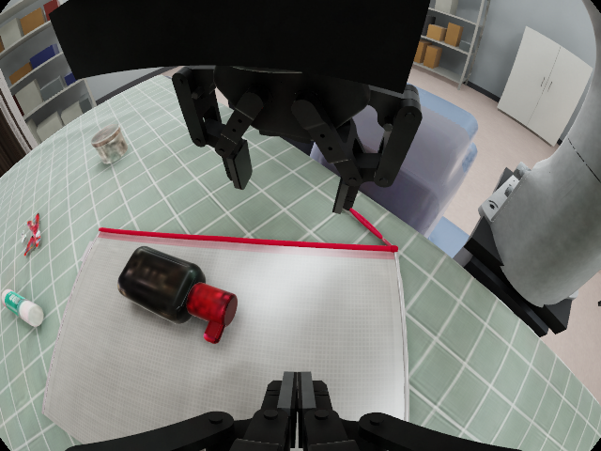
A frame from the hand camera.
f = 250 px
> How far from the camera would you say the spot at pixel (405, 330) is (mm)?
Approximately 186 millimeters.
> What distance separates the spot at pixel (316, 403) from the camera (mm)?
It's roughly 86 millimeters from the lens.
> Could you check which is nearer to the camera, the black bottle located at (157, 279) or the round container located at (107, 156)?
The black bottle is the nearer one.
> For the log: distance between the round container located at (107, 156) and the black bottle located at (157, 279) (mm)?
Around 285 millimeters.
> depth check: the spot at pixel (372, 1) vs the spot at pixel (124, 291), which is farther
Probably the spot at pixel (124, 291).
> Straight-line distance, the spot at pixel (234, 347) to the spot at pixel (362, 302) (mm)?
Approximately 112 millimeters.
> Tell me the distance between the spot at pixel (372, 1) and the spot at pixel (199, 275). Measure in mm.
Close to 203 millimeters.
